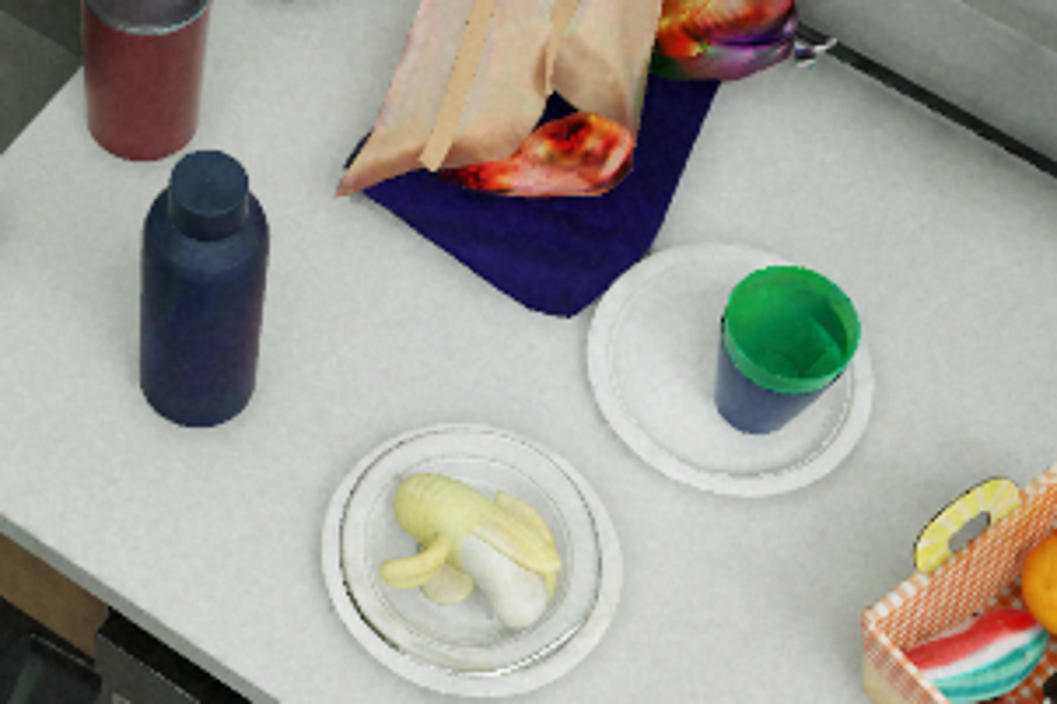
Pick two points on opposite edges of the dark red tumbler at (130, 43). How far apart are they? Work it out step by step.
Actual size ≈ 7.8 cm
Edge pixels: (80, 43), (205, 43)
Size in pixels = 205 - 80 = 125 px
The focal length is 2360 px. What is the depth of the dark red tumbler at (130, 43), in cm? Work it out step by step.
Depth = focal length * actual size / size in pixels = 2360 * 7.8 / 125 = 147.3 cm
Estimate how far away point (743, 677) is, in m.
1.39
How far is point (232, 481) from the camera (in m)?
1.45
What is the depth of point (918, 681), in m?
1.29
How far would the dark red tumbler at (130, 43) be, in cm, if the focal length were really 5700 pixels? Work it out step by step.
Depth = focal length * actual size / size in pixels = 5700 * 7.8 / 125 = 355.7 cm
